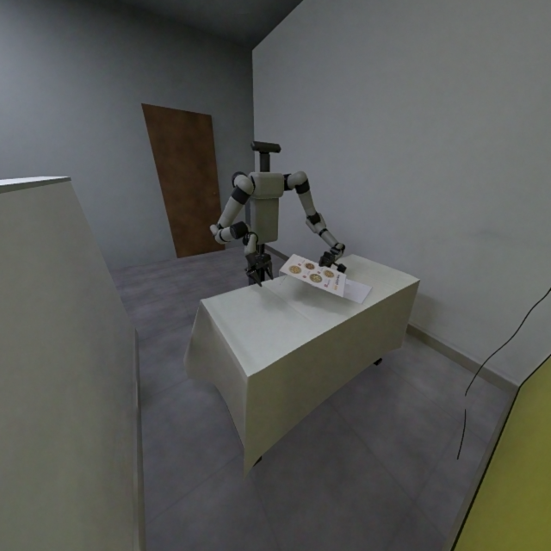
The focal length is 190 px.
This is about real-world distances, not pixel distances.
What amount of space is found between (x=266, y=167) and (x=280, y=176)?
0.290 feet

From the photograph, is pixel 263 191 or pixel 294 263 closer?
pixel 294 263

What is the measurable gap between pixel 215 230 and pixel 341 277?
26.10 inches

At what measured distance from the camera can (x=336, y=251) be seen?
108.8 cm

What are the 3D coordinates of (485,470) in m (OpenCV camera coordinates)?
(0.982, 0.914, 0.902)

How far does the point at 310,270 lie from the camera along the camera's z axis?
92.6 centimetres

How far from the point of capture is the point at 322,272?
94.0cm

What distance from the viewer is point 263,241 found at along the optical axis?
124.4 centimetres

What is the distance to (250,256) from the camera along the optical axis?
2.596 feet

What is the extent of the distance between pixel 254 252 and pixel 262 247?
24.61 inches

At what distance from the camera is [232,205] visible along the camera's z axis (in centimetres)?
97.6

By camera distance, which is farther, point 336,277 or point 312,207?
point 312,207

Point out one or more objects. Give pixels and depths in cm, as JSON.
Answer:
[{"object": "white thai food menu stand", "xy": [323, 281], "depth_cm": 87.6}]

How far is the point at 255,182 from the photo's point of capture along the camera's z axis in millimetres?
1042

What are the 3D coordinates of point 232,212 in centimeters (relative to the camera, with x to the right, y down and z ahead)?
(-22.0, -32.6, 99.2)

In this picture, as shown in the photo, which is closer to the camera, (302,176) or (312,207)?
(302,176)

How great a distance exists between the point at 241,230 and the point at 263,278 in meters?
0.773

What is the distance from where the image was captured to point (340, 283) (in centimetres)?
89.2
